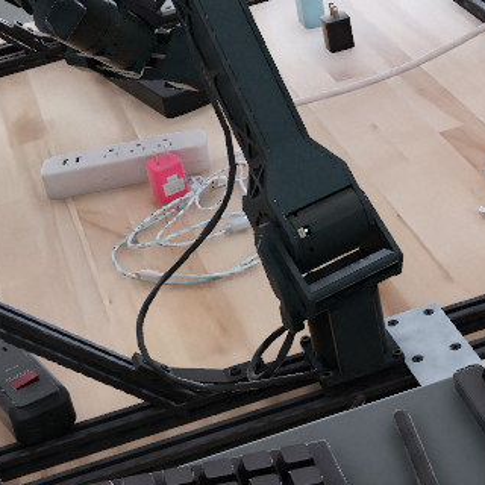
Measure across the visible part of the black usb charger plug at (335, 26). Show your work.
Actual size ≈ 3.4 cm
Endpoints: (322, 29), (351, 23)
Apparent size = √((351 − 322)² + (29 − 23)²) = 30 px
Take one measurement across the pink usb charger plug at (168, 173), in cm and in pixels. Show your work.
Actual size ≈ 3.6 cm
Endpoints: (148, 178), (183, 170)
Apparent size = √((183 − 148)² + (178 − 170)²) = 36 px
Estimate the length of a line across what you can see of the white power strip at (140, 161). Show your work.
Actual size ≈ 17.6 cm
Endpoints: (42, 180), (208, 148)
Apparent size = √((208 − 42)² + (180 − 148)²) = 169 px
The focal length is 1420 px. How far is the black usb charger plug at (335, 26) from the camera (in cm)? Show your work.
Depth = focal length × actual size ÷ apparent size = 1420 × 3.4 ÷ 30 = 160.9 cm
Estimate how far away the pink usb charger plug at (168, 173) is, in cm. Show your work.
Depth = focal length × actual size ÷ apparent size = 1420 × 3.6 ÷ 36 = 142.0 cm
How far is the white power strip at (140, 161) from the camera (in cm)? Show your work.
Depth = focal length × actual size ÷ apparent size = 1420 × 17.6 ÷ 169 = 147.9 cm
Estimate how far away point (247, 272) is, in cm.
127.2
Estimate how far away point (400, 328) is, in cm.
109.6
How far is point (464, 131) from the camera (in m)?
1.425
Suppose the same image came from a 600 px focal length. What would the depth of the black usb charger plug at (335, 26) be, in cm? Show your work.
Depth = focal length × actual size ÷ apparent size = 600 × 3.4 ÷ 30 = 68.0 cm
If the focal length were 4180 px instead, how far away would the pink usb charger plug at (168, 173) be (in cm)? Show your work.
Depth = focal length × actual size ÷ apparent size = 4180 × 3.6 ÷ 36 = 418.0 cm
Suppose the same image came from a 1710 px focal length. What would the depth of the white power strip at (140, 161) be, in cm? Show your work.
Depth = focal length × actual size ÷ apparent size = 1710 × 17.6 ÷ 169 = 178.1 cm
